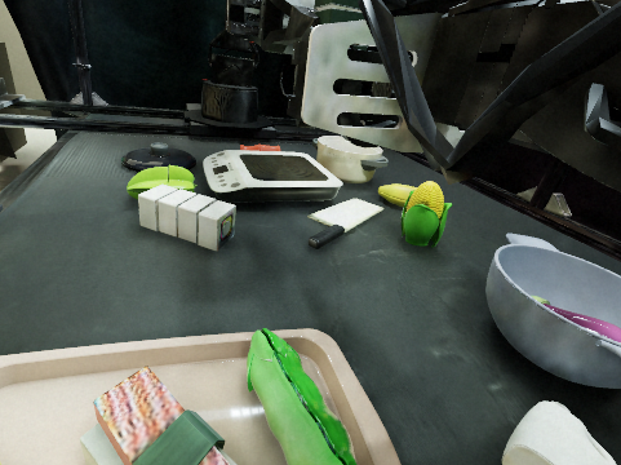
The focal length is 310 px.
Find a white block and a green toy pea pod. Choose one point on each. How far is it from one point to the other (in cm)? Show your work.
White block: pixel (172, 217), depth: about 31.5 cm
Green toy pea pod: pixel (288, 430), depth: about 14.7 cm
Difference in the image plane: about 14.9 cm
Depth difference = 31.5 - 14.7 = 16.8 cm
Total distance = sqrt(difference in the image plane^2 + depth difference^2) = sqrt(14.9^2 + 16.8^2) = 22.5 cm
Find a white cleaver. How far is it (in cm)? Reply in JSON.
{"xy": [335, 215], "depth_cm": 41.4}
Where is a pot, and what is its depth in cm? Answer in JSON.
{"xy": [535, 274], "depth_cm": 28.6}
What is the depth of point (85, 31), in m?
0.71
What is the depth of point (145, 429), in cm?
12.9
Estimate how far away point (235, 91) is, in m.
0.67
